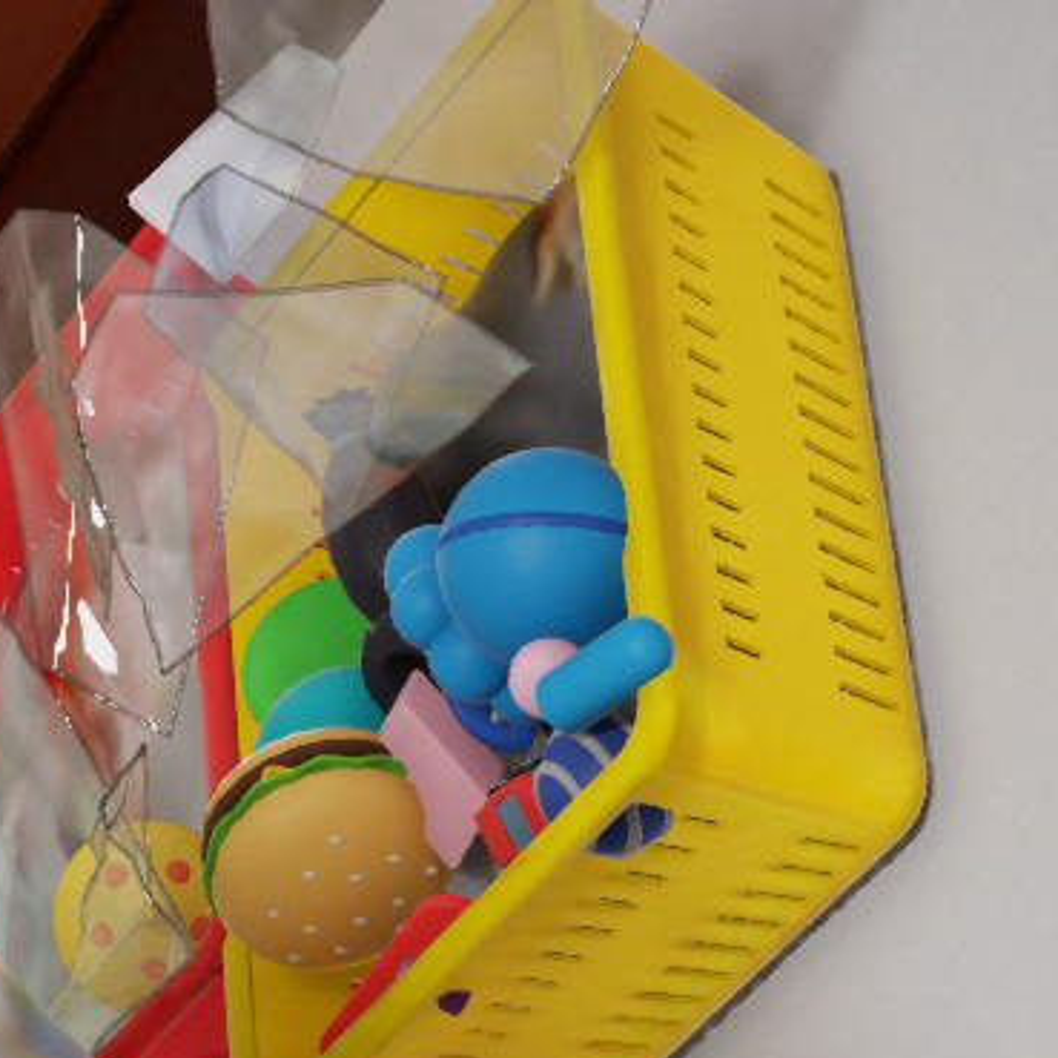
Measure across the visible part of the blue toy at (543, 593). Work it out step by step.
Real span: about 2.5 cm
Opposite edges: (453, 622), (621, 569)
Span in pixels = sqrt((621 - 453)^2 + (622 - 569)^2) = 176 px
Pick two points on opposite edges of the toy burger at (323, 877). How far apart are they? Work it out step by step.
Real span: about 3.6 cm
Opposite edges: (264, 746), (361, 962)
Span in pixels = sqrt((361 - 264)^2 + (962 - 746)^2) = 237 px
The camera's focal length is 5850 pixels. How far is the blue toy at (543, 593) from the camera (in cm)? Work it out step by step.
Depth = focal length * real span / span in pixels = 5850 * 2.5 / 176 = 83.1 cm
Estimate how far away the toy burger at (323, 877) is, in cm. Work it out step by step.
Depth = focal length * real span / span in pixels = 5850 * 3.6 / 237 = 88.9 cm
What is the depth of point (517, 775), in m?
0.816
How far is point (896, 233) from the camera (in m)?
0.868
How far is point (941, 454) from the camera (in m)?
0.840
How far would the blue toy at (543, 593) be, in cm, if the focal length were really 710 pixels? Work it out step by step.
Depth = focal length * real span / span in pixels = 710 * 2.5 / 176 = 10.1 cm
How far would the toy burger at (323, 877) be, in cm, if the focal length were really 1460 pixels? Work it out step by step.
Depth = focal length * real span / span in pixels = 1460 * 3.6 / 237 = 22.2 cm
